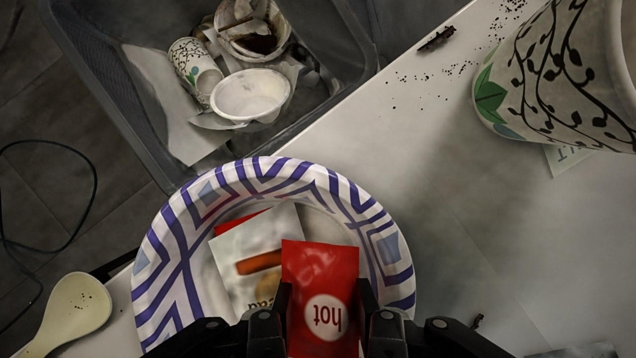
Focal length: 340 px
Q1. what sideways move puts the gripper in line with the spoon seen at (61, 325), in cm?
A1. I'd say 16.1 cm to the left.

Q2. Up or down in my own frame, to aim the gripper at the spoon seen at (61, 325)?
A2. Move the gripper down.

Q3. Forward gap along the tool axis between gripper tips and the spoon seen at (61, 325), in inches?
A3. 1.2 in in the pointing direction.

